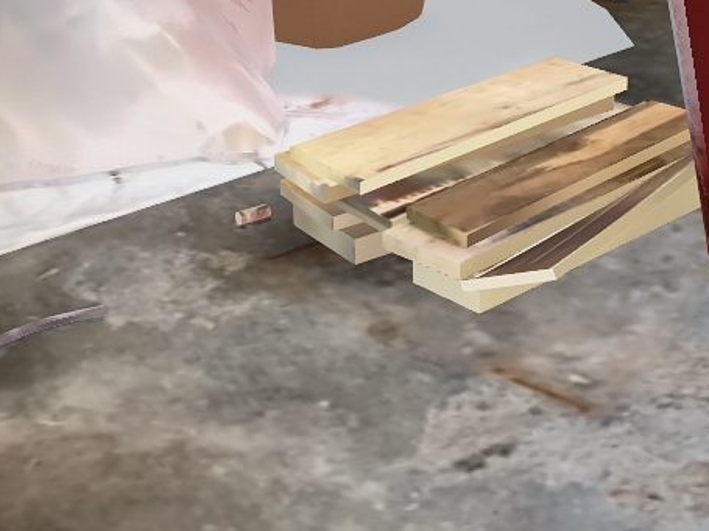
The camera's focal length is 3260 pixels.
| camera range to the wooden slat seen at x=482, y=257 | 5.4 feet |
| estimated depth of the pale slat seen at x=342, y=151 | 5.6 feet |
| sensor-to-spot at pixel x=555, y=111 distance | 5.7 feet |
